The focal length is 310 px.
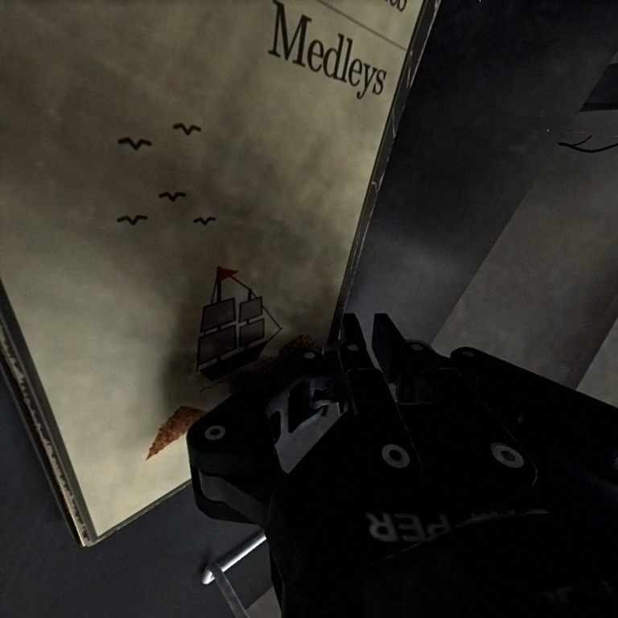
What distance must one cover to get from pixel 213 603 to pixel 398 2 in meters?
0.38

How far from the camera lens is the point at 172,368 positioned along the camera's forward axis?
86 mm

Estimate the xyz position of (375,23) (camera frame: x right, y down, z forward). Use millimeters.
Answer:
(16, -69, 75)

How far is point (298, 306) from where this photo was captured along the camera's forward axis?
111 millimetres

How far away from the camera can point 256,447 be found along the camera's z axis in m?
0.08

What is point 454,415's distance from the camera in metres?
0.08

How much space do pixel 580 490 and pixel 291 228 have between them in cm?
9.5

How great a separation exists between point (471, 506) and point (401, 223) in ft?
0.47

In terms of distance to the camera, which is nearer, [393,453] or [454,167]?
[393,453]

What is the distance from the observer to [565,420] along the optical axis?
90 mm

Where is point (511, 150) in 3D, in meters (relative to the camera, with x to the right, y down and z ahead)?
(0.163, -0.128, 0.247)

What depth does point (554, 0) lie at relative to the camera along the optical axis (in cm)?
17.8

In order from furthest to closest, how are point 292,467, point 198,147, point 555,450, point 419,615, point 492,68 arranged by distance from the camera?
point 292,467
point 492,68
point 555,450
point 198,147
point 419,615

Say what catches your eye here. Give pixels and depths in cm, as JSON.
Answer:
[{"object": "white wire shelf rack", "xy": [236, 606], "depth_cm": 18.0}]

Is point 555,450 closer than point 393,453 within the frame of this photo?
No

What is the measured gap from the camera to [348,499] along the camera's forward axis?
67 millimetres

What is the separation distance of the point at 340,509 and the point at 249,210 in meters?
0.07

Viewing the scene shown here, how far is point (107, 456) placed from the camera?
0.09 meters
